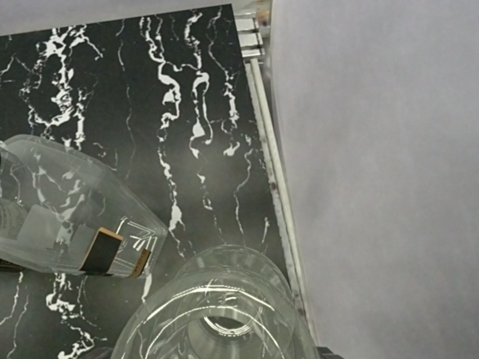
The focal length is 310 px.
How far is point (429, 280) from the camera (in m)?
0.097
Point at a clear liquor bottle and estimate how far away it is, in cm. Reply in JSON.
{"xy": [87, 234], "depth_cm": 17.3}
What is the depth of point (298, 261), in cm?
35.3
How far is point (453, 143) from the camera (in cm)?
8.1
